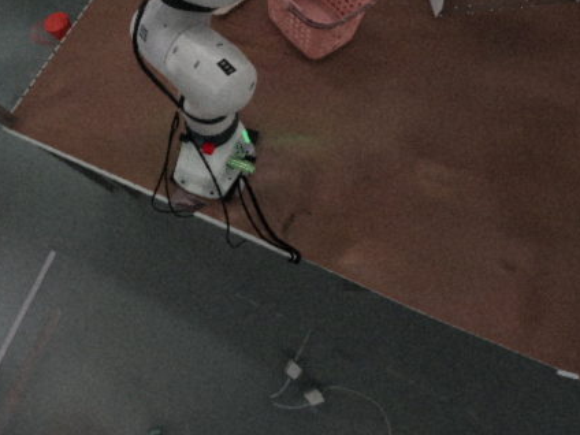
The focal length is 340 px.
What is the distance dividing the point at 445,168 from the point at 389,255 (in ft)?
0.802

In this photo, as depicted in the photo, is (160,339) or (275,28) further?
(160,339)

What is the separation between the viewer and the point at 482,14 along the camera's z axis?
3.189 feet

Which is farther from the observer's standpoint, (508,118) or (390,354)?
(390,354)

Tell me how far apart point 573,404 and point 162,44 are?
5.658 feet

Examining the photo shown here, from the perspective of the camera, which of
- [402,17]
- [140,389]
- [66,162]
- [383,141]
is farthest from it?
[140,389]

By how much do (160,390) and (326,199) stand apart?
3.548ft

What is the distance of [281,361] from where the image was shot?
1456 mm

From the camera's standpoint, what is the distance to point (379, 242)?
32.74 inches

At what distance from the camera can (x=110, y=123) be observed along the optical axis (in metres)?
0.840

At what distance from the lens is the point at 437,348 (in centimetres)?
151.3

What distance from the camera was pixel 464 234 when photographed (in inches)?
33.41

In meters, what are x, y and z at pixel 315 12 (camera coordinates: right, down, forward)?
(0.069, -0.607, 0.944)

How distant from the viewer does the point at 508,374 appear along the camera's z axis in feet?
4.975

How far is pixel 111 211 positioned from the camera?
4.936 ft

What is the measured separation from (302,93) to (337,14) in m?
0.273

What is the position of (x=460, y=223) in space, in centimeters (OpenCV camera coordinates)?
(34.2, -0.6, 85.3)
